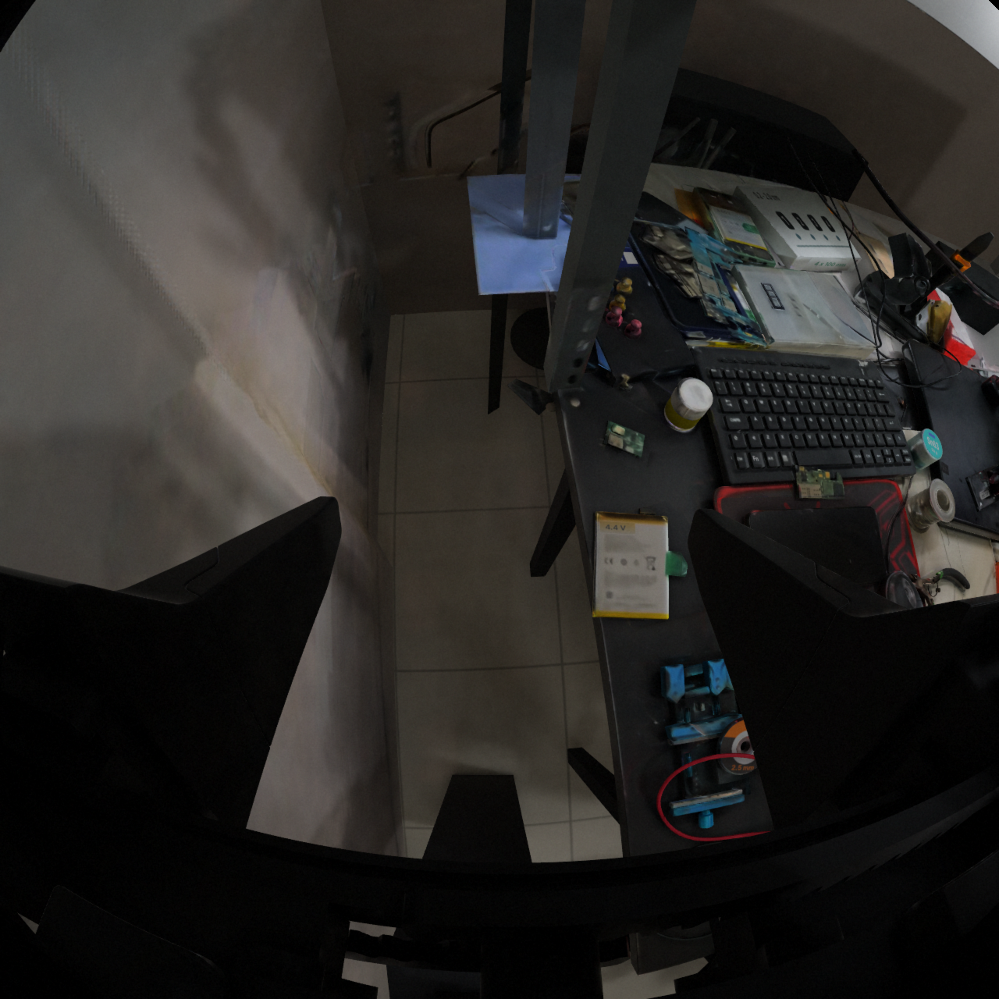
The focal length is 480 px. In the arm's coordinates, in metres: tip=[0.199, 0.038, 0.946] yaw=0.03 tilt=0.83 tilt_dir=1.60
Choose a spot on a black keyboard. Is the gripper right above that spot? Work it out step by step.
Black keyboard: pixel (752, 421)
Spot straight below the gripper: (493, 649)
Offset right in the picture ~ 0.239 m
Offset up in the picture ~ 0.181 m
Picture right, in the arm's axes = (cos(yaw), sin(yaw)) = (cos(0.03), sin(0.03)) = (1.000, 0.030)
Picture up, in the arm's axes = (-sin(yaw), cos(yaw)) = (-0.030, 1.000)
Move = offset right * picture right + offset up * picture up = 0.239 * (1.000, 0.030) + 0.181 * (-0.030, 1.000) = (0.234, 0.188) m
New position = tip + move = (0.199, 0.038) + (0.234, 0.188) = (0.433, 0.226) m
Length of the move = sqrt(0.234**2 + 0.188**2) = 0.300 m
Lined up (within 0.02 m)? 0.300 >= 0.02, so no
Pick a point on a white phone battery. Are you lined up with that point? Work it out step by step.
White phone battery: pixel (644, 581)
Spot straight below the gripper: (493, 649)
Offset right in the picture ~ 0.119 m
Offset up in the picture ~ 0.033 m
Picture right, in the arm's axes = (cos(yaw), sin(yaw)) = (cos(0.03), sin(0.03)) = (1.000, 0.030)
Picture up, in the arm's axes = (-sin(yaw), cos(yaw)) = (-0.030, 1.000)
Move = offset right * picture right + offset up * picture up = 0.119 * (1.000, 0.030) + 0.033 * (-0.030, 1.000) = (0.118, 0.037) m
New position = tip + move = (0.199, 0.038) + (0.118, 0.037) = (0.317, 0.075) m
Length of the move = sqrt(0.118**2 + 0.037**2) = 0.124 m
Lined up (within 0.02 m)? 0.124 >= 0.02, so no
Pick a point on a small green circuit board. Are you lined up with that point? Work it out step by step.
Small green circuit board: pixel (816, 485)
Spot straight below the gripper: (493, 649)
Offset right in the picture ~ 0.303 m
Offset up in the picture ~ 0.118 m
Picture right, in the arm's axes = (cos(yaw), sin(yaw)) = (cos(0.03), sin(0.03)) = (1.000, 0.030)
Picture up, in the arm's axes = (-sin(yaw), cos(yaw)) = (-0.030, 1.000)
Move = offset right * picture right + offset up * picture up = 0.303 * (1.000, 0.030) + 0.118 * (-0.030, 1.000) = (0.299, 0.127) m
New position = tip + move = (0.199, 0.038) + (0.299, 0.127) = (0.498, 0.165) m
Length of the move = sqrt(0.299**2 + 0.127**2) = 0.325 m
Lined up (within 0.02 m)? 0.325 >= 0.02, so no
